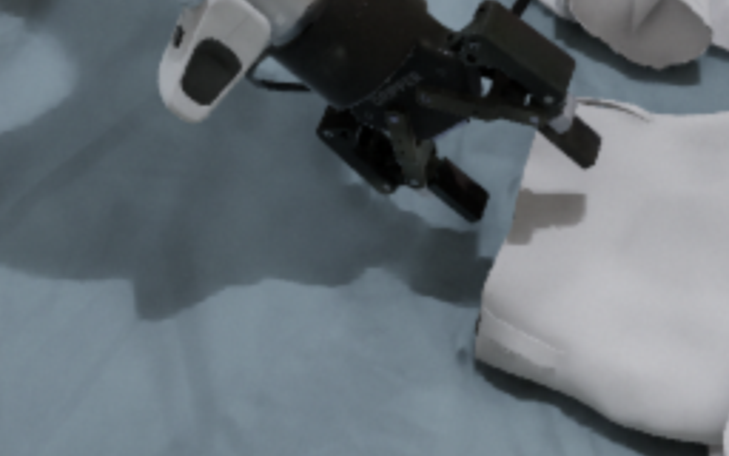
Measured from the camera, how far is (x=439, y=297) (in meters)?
0.842

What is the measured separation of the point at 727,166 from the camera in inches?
32.37

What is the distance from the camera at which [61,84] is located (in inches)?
37.56

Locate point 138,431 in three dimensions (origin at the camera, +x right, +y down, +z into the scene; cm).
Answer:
(-11.7, 10.6, 78.5)

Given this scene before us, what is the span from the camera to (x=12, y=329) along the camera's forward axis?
2.729 feet

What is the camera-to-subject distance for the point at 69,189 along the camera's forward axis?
35.42 inches

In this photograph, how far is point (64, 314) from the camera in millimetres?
837

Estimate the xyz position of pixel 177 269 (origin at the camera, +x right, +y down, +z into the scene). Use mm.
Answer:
(-104, 23, 851)

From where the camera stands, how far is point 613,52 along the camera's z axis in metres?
0.940

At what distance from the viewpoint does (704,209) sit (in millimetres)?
804

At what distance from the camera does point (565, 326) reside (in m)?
0.769
